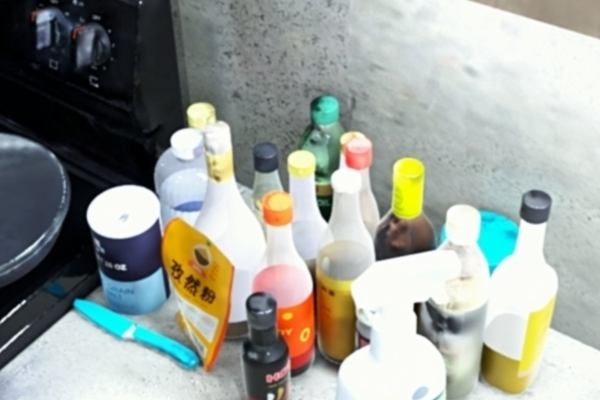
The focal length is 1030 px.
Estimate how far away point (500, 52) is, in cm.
102.6
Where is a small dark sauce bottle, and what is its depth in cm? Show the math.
Pixel: (262, 388)
Opposite edges: (240, 352), (289, 349)
Size in pixels = sqrt((289 - 240)^2 + (352 - 349)^2) = 49 px
True size ≈ 5.2 cm
Distance = focal length * true size / size in pixels = 1030 * 5.2 / 49 = 109.3 cm
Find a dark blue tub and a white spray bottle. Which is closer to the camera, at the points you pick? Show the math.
Dark blue tub: at (137, 242), depth ≈ 120.0 cm
White spray bottle: at (412, 383), depth ≈ 98.7 cm
Comparison: 98.7 < 120.0
Closer to the camera: white spray bottle
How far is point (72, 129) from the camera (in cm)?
140.1
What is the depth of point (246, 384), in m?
1.13
